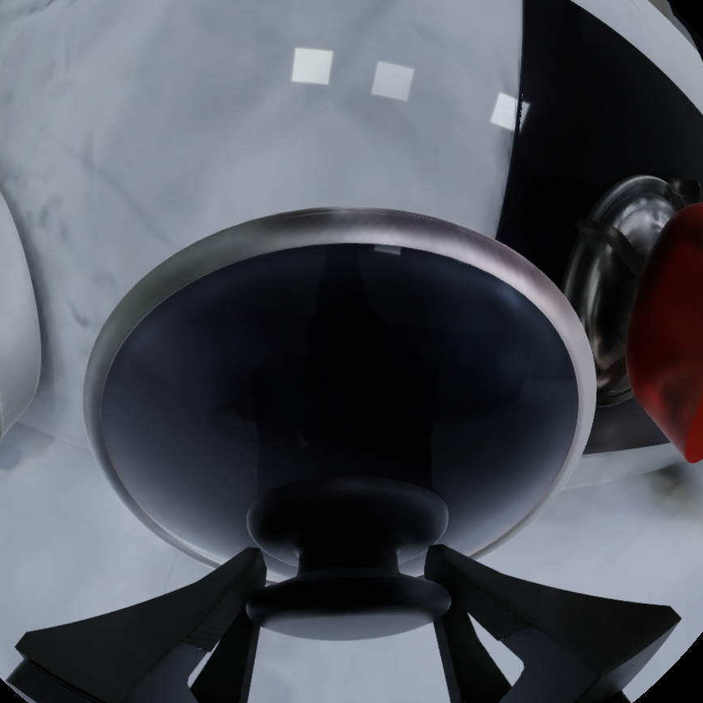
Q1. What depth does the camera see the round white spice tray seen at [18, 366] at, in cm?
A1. 16.6 cm

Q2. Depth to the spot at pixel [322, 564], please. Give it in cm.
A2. 7.3 cm

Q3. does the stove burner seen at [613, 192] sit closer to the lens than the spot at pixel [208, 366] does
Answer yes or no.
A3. no

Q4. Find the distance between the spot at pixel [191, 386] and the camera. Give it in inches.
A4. 2.9 in

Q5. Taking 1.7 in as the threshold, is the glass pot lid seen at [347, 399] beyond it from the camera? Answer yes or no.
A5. yes

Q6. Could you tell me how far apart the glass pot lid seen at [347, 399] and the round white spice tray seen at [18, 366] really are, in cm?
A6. 28.3 cm

